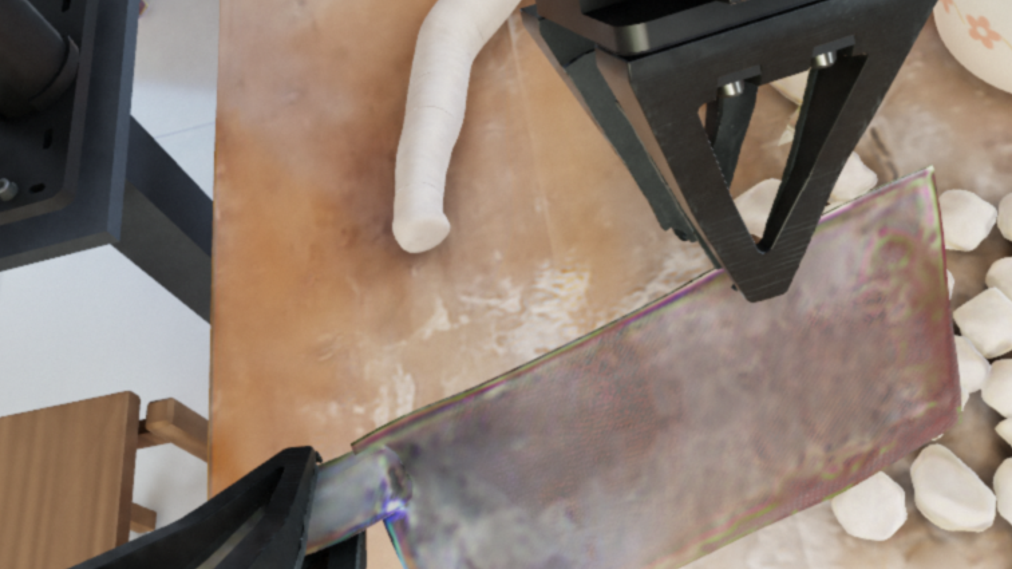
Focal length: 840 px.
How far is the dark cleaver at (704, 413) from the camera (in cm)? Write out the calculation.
True size ≈ 19.6 cm
Endpoints: (400, 561), (949, 296)
Size in pixels = √((949 - 400)² + (561 - 296)²) = 610 px
Depth = focal length · true size / size in pixels = 840 · 19.6 / 610 = 27.0 cm
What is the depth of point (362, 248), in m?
0.463
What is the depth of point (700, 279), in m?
0.245
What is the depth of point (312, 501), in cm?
23.4
